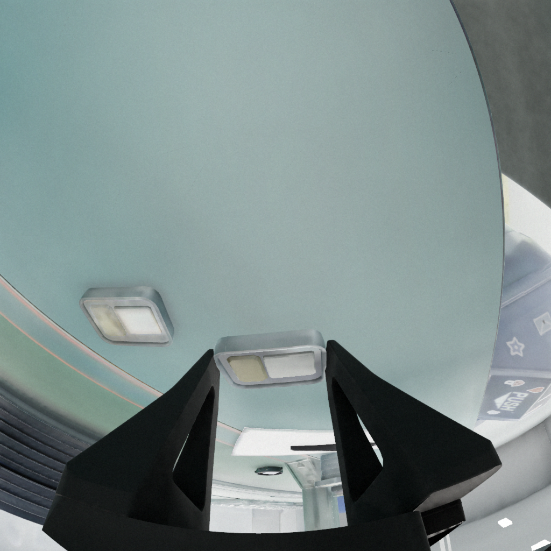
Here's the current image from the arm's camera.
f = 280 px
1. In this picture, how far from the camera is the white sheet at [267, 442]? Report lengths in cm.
25.8 cm
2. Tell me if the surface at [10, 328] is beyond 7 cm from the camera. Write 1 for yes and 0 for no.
1
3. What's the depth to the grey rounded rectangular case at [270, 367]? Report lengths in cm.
10.9 cm
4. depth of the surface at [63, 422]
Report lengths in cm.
27.7 cm
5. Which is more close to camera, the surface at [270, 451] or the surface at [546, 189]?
the surface at [546, 189]
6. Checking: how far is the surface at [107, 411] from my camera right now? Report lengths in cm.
22.5 cm
